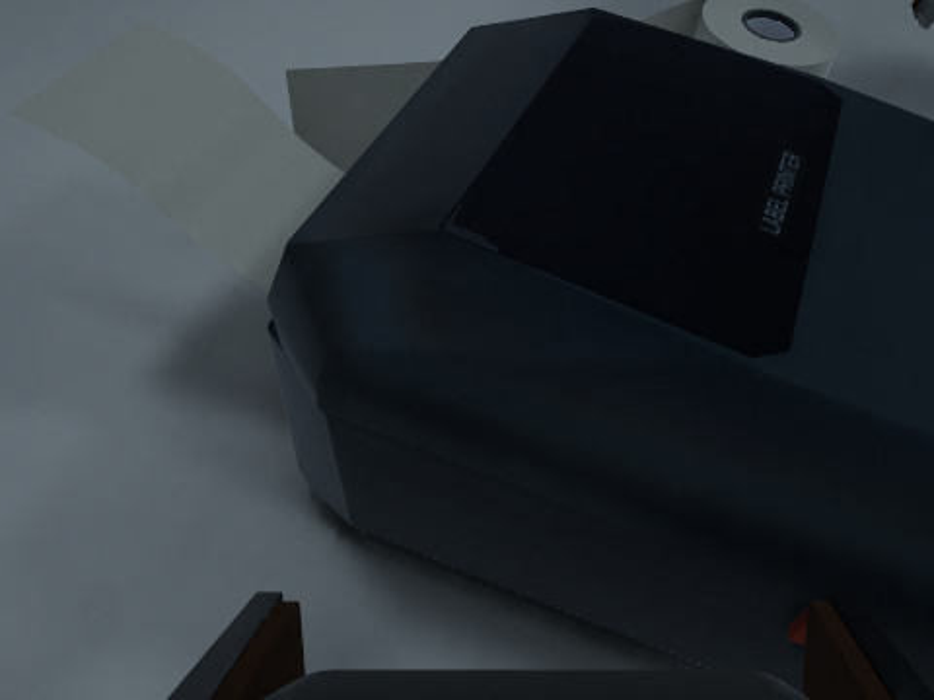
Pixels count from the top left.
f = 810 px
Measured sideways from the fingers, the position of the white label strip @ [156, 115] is 12.1 cm left.
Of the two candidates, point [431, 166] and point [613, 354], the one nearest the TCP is point [613, 354].
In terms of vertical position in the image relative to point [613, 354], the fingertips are further down.
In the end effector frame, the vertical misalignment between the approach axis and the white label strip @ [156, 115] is 8.7 cm up.
